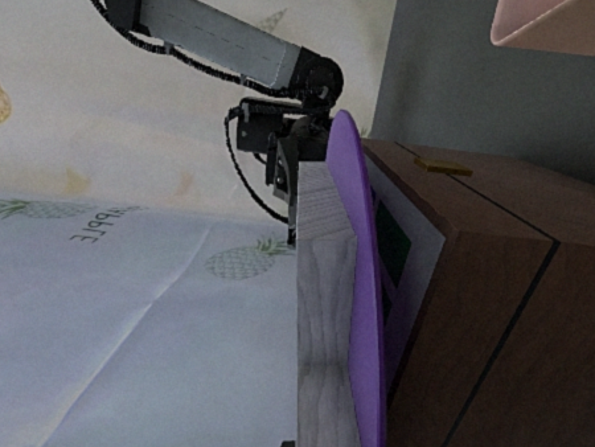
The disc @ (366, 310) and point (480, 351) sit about 4.4cm from each other.
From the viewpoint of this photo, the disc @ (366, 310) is 7.2cm away.
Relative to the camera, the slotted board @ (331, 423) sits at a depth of 8.2cm.
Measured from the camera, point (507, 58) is 22.6cm away.
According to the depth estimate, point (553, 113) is 17.8cm from the camera.
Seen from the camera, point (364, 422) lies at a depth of 7.4cm.
